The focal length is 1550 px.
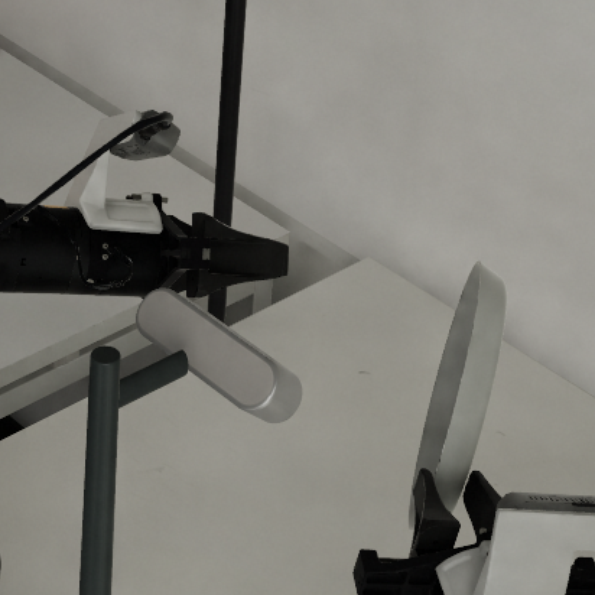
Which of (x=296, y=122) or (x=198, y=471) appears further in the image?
(x=296, y=122)

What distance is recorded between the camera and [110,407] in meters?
0.65

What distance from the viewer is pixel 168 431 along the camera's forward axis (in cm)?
144.1

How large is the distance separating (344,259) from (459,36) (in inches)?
13.37

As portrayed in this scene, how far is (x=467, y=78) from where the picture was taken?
1.50 meters

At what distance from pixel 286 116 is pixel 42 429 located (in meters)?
0.49

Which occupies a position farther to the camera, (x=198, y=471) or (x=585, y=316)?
(x=585, y=316)

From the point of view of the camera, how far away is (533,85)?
1443 mm

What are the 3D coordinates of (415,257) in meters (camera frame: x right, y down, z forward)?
(0.125, -0.042, 1.650)

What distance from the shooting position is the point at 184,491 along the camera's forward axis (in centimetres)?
137.6

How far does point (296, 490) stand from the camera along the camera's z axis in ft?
4.55

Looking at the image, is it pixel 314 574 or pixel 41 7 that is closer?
pixel 314 574

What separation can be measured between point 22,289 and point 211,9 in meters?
0.83

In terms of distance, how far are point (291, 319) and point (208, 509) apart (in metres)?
0.30

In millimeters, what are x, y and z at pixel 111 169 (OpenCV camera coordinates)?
(-215, -148, 1801)

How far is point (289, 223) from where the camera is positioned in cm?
178.6

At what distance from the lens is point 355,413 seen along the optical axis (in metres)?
1.48
